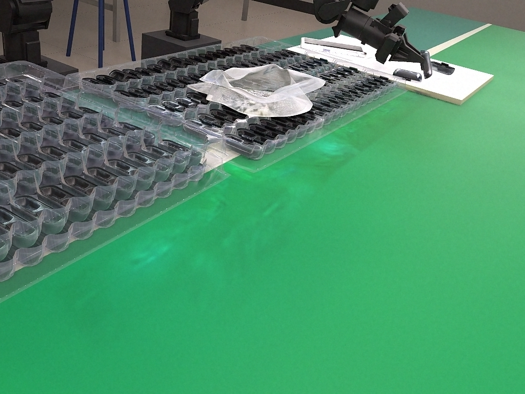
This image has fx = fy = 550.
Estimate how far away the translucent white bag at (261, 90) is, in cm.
93.7
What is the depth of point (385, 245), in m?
0.640
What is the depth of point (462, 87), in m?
1.268
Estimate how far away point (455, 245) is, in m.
0.661
